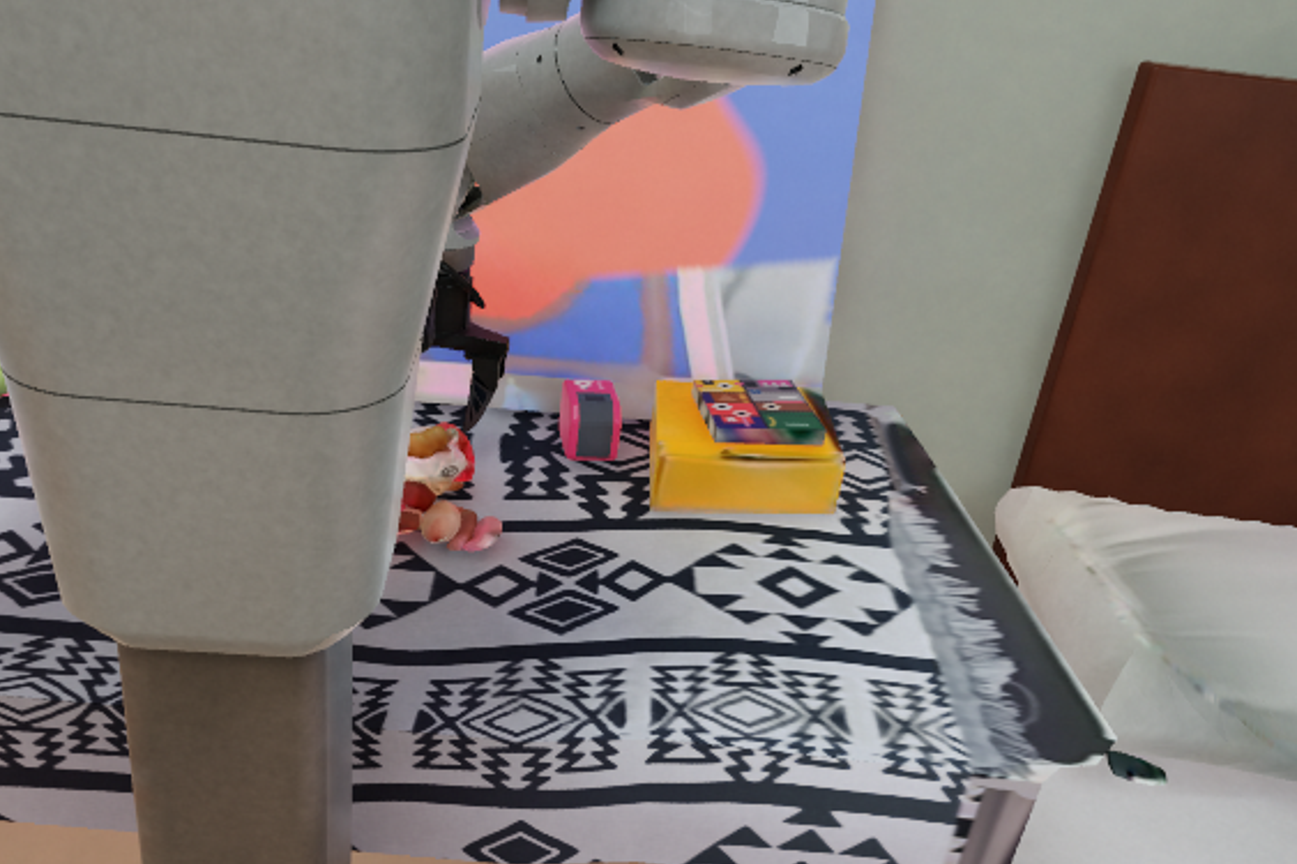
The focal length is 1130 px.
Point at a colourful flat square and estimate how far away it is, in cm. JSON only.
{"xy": [729, 420], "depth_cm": 108.4}
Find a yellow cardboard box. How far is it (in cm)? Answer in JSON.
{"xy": [761, 482], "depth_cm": 107.0}
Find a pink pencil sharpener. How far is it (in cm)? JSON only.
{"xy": [588, 404], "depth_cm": 112.4}
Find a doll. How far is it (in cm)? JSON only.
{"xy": [464, 521], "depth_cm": 98.6}
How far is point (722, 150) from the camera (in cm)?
118.1
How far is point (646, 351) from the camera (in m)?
1.222
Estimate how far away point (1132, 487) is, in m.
1.462
